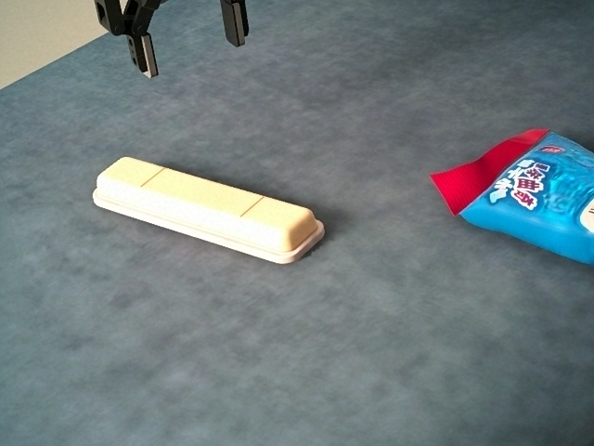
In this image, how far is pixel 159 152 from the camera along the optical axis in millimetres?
1292

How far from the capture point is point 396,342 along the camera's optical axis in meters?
1.04

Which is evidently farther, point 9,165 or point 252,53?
point 252,53

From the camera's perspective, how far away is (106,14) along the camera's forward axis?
46.18 inches

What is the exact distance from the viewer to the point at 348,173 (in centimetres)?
123.1

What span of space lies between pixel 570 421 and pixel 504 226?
20.5 cm

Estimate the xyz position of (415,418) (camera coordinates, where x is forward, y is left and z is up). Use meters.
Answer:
(0.979, -0.075, -0.124)

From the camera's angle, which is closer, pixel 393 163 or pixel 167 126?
pixel 393 163

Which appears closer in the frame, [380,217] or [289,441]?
[289,441]

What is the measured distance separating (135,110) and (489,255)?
393 millimetres

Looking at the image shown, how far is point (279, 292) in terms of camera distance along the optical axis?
110.9 cm

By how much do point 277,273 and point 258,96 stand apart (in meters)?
0.27

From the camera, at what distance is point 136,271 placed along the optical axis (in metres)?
1.15

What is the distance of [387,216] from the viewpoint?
1.17 meters

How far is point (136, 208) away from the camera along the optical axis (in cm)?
121.1

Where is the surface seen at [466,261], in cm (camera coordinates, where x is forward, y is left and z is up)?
(111.3, -12.3, -2.8)

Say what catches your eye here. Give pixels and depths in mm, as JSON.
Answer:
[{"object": "blue snack bag", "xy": [547, 212], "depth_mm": 1097}, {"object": "beige long case", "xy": [258, 221], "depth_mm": 1145}]

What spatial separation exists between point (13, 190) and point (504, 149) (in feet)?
1.32
